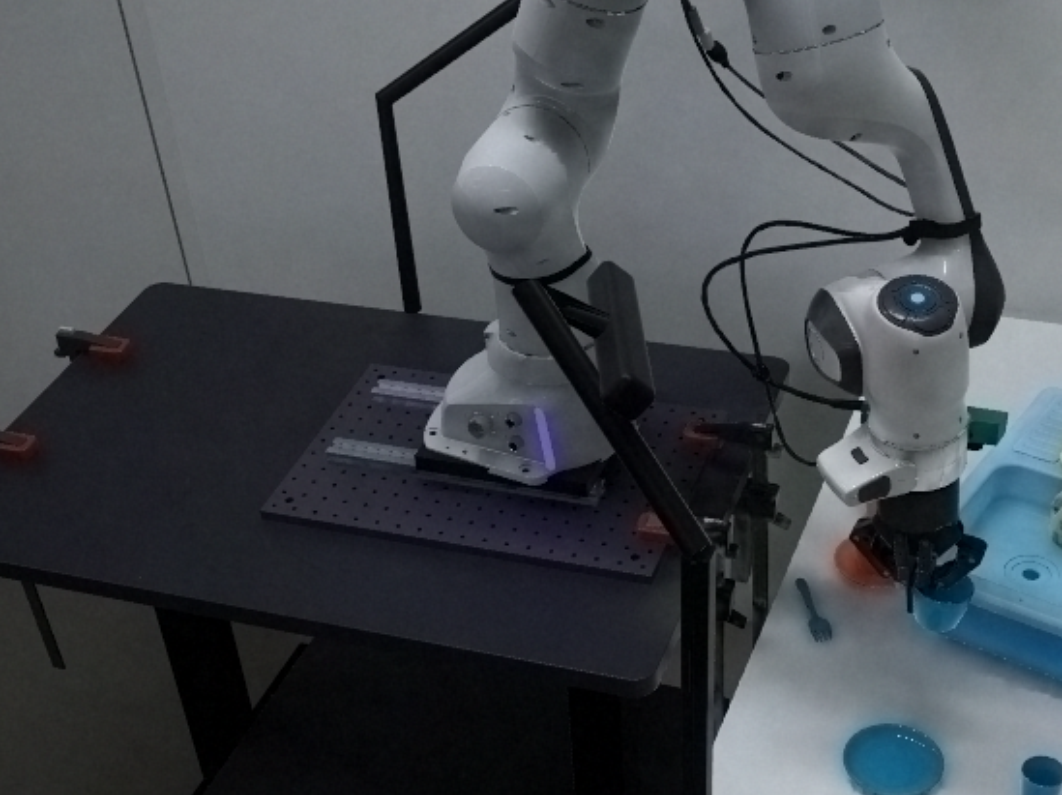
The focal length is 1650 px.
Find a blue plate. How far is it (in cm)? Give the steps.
Position in the image: (883, 765)
Edge pixels: (843, 761), (944, 761)
Size in the image = 944 − 843 = 101 px
Actual size ≈ 9.8 cm
Depth = focal length × actual size / size in the image = 1650 × 9.8 / 101 = 160.1 cm
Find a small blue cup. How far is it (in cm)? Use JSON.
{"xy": [1045, 794], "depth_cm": 155.2}
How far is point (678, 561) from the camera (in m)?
1.742
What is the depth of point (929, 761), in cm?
164.8
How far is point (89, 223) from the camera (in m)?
2.775
